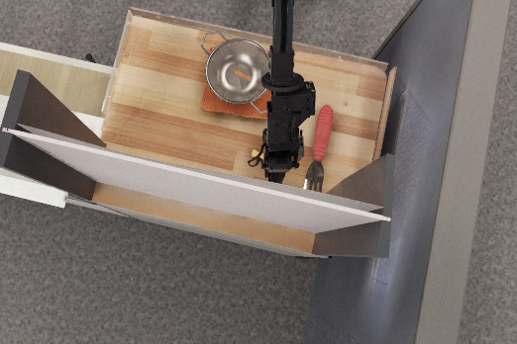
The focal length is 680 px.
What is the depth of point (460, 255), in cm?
72.4
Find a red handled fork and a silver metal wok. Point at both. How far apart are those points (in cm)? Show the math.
Red handled fork: pixel (322, 137), depth ≈ 97.3 cm
Silver metal wok: pixel (232, 85), depth ≈ 99.8 cm
Gap across the image ≈ 14.9 cm
Depth gap = 99.8 - 97.3 = 2.5 cm
Straight-line distance = √(gap across the image² + depth gap²) = √(14.9² + 2.5²) = 15.1 cm
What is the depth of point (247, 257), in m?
1.545
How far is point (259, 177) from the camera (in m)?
0.981
